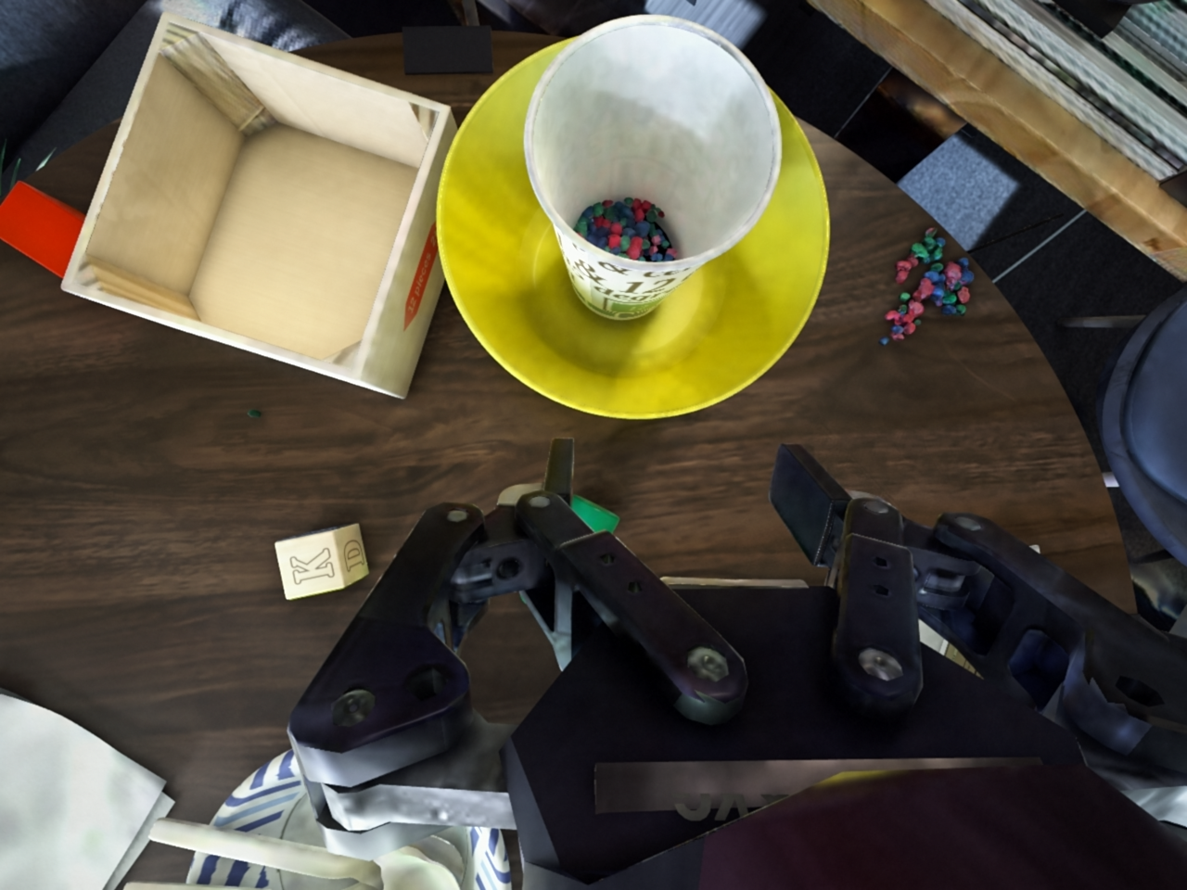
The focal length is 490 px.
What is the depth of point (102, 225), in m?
0.216
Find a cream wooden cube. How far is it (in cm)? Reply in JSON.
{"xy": [303, 573], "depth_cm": 24.2}
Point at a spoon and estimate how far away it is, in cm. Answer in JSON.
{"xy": [232, 839], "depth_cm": 22.8}
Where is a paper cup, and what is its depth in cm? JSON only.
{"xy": [686, 90], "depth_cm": 19.1}
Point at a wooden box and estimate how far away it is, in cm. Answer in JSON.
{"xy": [258, 199], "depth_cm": 27.3}
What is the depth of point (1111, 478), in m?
1.087
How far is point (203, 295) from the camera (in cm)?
26.9
